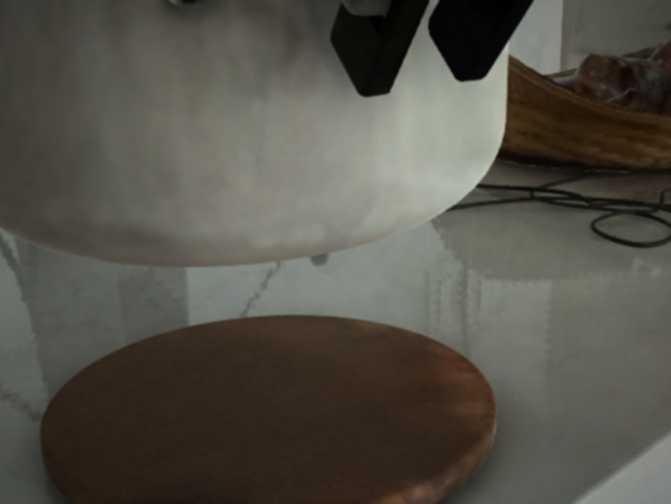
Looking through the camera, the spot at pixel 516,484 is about 347 millimetres away.
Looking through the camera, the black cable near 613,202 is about 710 millimetres away.
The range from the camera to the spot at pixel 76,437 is 366 millimetres.
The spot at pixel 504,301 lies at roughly 527 millimetres from the camera.
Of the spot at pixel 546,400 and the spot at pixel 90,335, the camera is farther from the spot at pixel 90,335.
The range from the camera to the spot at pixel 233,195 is 257 millimetres.
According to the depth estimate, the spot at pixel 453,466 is 339 millimetres from the camera.
